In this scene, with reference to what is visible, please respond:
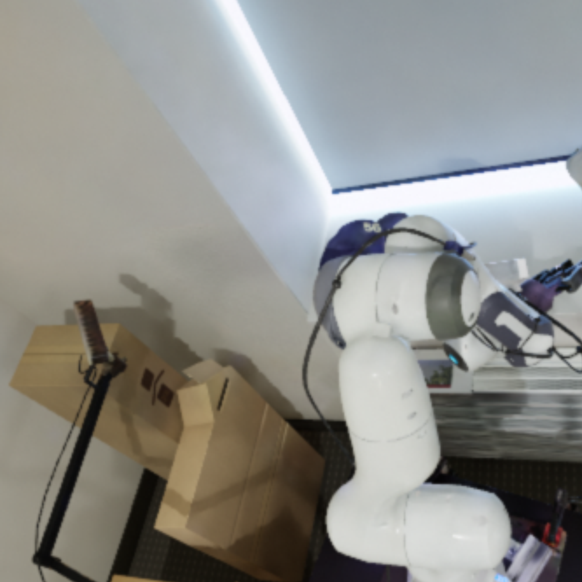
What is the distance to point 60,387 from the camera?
5.139 ft

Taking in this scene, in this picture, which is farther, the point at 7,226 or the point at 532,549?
the point at 7,226

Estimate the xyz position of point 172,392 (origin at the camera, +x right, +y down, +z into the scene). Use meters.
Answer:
(-0.304, 0.262, 1.765)

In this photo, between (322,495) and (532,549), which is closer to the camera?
(532,549)

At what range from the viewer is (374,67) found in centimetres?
145.5

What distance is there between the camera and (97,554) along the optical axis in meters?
2.258

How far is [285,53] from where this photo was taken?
1470 mm

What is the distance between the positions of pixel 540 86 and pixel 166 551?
6.287 feet

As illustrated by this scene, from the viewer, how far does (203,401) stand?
1.699 metres

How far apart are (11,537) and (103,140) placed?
4.199 feet

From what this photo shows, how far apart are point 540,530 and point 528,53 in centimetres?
95.1

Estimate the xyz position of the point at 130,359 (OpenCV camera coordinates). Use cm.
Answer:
(-37.9, 16.1, 162.5)

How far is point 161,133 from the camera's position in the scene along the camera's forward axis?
1209 millimetres

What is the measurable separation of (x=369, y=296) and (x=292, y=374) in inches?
48.52

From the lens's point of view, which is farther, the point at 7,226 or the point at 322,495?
the point at 322,495

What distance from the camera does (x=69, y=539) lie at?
7.065 ft

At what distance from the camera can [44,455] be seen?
2080mm
